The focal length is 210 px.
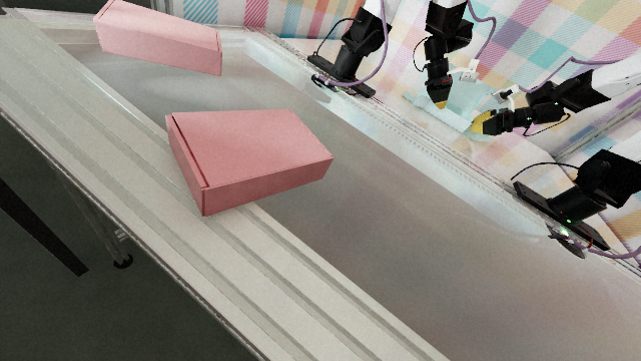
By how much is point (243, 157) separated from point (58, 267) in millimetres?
968

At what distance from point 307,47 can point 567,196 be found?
782mm

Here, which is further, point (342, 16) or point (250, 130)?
point (342, 16)

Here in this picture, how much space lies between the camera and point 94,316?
646 millimetres

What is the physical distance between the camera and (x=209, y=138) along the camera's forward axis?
203mm

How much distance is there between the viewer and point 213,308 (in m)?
0.155

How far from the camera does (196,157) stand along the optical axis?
182mm

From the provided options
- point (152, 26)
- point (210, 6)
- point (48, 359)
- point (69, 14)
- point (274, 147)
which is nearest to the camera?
point (274, 147)

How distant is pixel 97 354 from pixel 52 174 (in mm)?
738

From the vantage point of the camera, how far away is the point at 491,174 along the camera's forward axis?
54.2cm

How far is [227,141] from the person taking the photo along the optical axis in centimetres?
20.9

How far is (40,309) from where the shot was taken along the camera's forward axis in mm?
617

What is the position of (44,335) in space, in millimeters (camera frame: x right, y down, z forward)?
(-768, 431, 588)

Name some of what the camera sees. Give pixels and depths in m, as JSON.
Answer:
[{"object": "folded pink paper box", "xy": [170, 38], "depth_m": 0.306}]

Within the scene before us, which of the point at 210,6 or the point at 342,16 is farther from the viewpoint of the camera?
the point at 342,16

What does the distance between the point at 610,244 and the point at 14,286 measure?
163.7 cm

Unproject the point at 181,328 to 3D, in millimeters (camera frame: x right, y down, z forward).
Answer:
(-459, 489, 699)

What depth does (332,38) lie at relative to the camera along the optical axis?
1.048 metres
